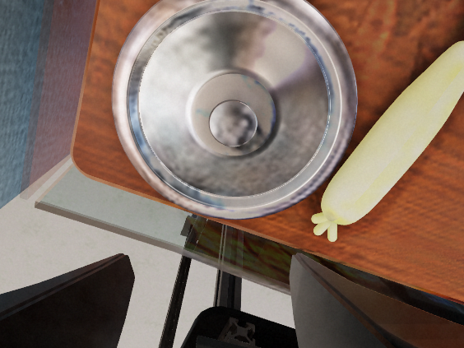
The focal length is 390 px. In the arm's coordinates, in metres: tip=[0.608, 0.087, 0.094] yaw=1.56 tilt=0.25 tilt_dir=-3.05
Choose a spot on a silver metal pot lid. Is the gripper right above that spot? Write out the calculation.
Silver metal pot lid: at (227, 116)
Where the gripper would land: (225, 167)
Error right in the picture: about 0.003 m
Error up in the picture: about 0.028 m
Picture right, in the arm's axes = (cos(yaw), sin(yaw)) = (cos(1.56), sin(1.56)) = (0.011, 1.000)
Picture up, in the arm's axes = (-sin(yaw), cos(yaw)) = (-1.000, 0.011)
Move = error right * picture right + error up * picture up = 0.003 * (0.011, 1.000) + 0.028 * (-1.000, 0.011) = (-0.028, 0.003) m
Goal = tip + move = (0.608, 0.087) + (-0.028, 0.003) = (0.580, 0.090) m
Distance to move = sqrt((-0.028)^2 + 0.003^2) = 0.028 m
Lined up (within 0.02 m)? 0.028 >= 0.02, so no
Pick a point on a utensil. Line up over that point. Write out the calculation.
Utensil: at (444, 85)
Where the gripper would land: (225, 167)
Error right in the picture: about 0.083 m
Error up in the picture: about 0.040 m
Picture right, in the arm's axes = (cos(yaw), sin(yaw)) = (cos(1.56), sin(1.56)) = (0.011, 1.000)
Picture up, in the arm's axes = (-sin(yaw), cos(yaw)) = (-1.000, 0.011)
Move = error right * picture right + error up * picture up = 0.083 * (0.011, 1.000) + 0.040 * (-1.000, 0.011) = (-0.039, 0.083) m
Goal = tip + move = (0.608, 0.087) + (-0.039, 0.083) = (0.569, 0.170) m
Distance to move = sqrt((-0.039)^2 + 0.083^2) = 0.092 m
Lined up before moving (within 0.02 m)? 0.092 >= 0.02, so no
